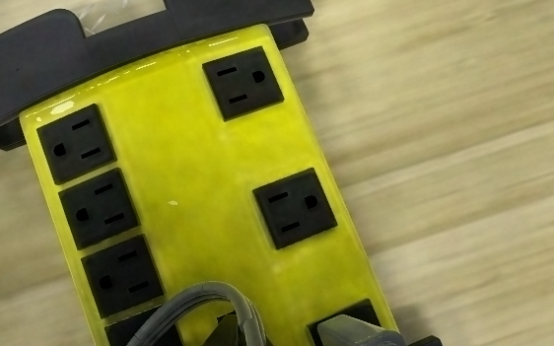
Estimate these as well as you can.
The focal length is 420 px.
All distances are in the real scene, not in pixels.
distance between the point at (16,88) and the point at (430,287) - 8 in.
depth to the point at (35,186) - 8 in.
distance from camera to the point at (70,323) - 8 in.
Euclidean distance the point at (35,186) to the point at (70,323) - 3 in.
the point at (274,121) range from camera - 7 in.
camera proximity the point at (430,287) vs the point at (27,29) - The point at (27,29).
depth to the point at (51,98) - 7 in.
distance camera to the point at (16,88) - 7 in.
